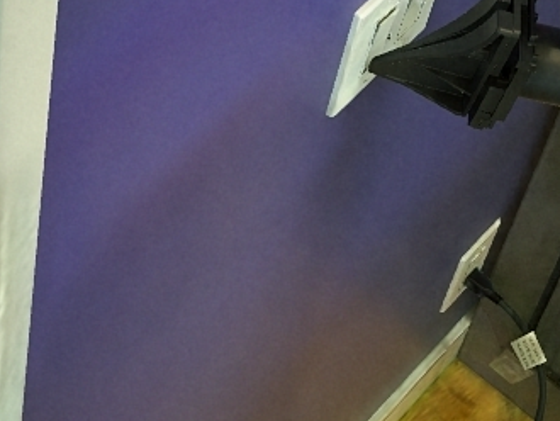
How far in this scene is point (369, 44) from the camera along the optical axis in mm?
1546

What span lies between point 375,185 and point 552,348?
31.69 inches

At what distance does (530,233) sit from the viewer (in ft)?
8.164

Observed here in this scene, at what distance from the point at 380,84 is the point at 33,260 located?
1.684 ft

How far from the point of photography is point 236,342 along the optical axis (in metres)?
1.805

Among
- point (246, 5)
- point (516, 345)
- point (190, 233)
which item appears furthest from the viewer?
point (516, 345)

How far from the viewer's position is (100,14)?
1113mm

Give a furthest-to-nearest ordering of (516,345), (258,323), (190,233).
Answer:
(516,345) → (258,323) → (190,233)

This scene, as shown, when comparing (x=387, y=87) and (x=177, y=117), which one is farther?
(x=387, y=87)

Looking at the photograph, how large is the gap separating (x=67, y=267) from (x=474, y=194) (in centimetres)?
100.7

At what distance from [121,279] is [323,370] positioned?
78.3cm

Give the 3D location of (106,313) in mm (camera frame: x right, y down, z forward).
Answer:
(-121, 72, 1448)

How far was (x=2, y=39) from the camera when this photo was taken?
3.286 ft

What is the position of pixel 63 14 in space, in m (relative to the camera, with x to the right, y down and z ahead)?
(-0.112, -0.102, 1.073)

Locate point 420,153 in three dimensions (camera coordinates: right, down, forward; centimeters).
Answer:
(13.0, -5.3, 193.3)

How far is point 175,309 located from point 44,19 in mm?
585

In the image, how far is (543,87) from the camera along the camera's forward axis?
5.018 ft

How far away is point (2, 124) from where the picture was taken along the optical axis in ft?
3.495

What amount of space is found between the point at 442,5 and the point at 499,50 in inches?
7.03

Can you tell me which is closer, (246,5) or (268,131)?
(246,5)

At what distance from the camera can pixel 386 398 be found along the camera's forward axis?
2.611 metres

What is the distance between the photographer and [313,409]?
2273mm

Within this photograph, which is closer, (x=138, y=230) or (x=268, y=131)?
(x=138, y=230)
